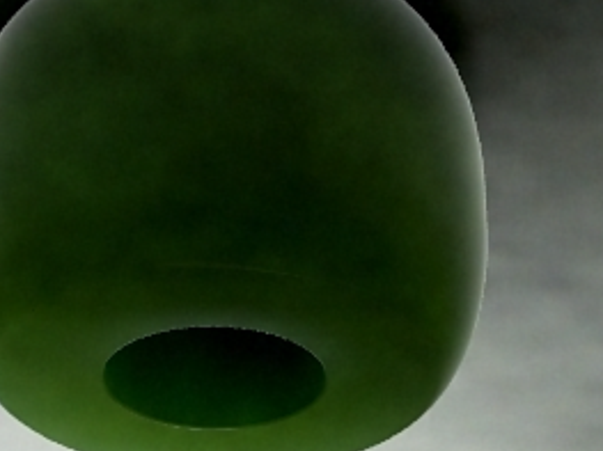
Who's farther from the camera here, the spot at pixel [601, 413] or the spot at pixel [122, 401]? The spot at pixel [601, 413].
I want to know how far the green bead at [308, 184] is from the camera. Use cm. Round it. 10 cm.
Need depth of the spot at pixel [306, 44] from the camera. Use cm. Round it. 10 cm.
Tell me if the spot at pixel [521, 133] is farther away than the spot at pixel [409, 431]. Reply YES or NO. NO.
